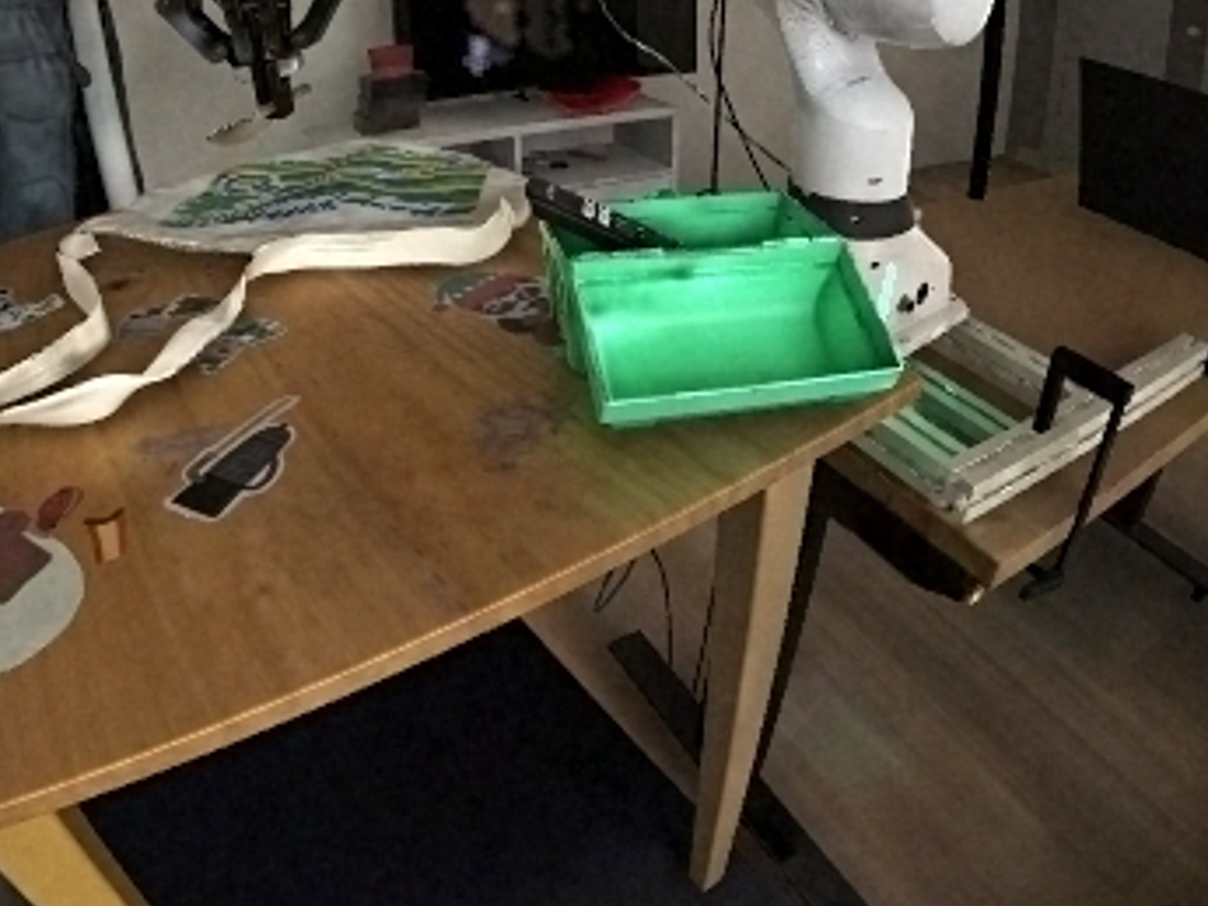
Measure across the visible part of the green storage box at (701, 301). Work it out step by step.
Actual size ~ 15.4 cm
Opposite edges: (553, 320), (864, 281)
Size in pixels = sqrt((864 - 553)**2 + (320 - 281)**2) = 313 px
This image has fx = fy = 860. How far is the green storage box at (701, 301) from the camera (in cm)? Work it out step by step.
Distance from the camera = focal length * actual size / size in pixels = 860 * 15.4 / 313 = 42.3 cm
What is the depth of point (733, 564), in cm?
45.5
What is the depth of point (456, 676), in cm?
90.7
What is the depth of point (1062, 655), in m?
1.31
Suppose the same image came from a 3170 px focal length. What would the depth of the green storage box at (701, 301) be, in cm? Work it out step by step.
Distance from the camera = focal length * actual size / size in pixels = 3170 * 15.4 / 313 = 156.0 cm
